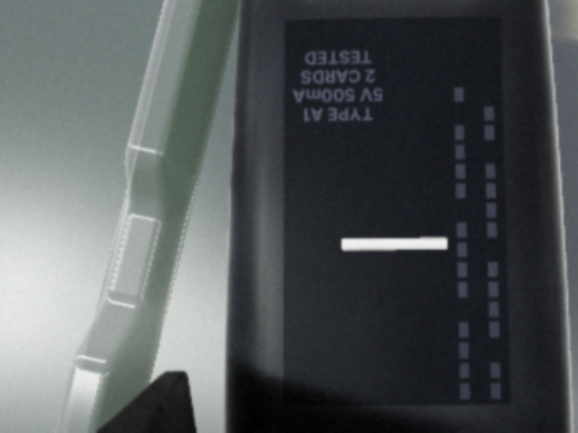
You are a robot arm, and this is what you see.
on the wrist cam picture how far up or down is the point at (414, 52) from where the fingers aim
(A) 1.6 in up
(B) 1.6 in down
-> A
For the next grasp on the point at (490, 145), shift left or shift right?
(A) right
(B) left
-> A
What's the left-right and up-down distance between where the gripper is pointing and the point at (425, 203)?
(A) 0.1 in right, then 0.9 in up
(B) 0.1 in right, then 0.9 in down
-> A
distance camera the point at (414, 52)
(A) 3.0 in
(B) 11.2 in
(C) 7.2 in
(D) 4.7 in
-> D
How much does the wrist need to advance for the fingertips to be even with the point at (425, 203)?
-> 0.5 in.
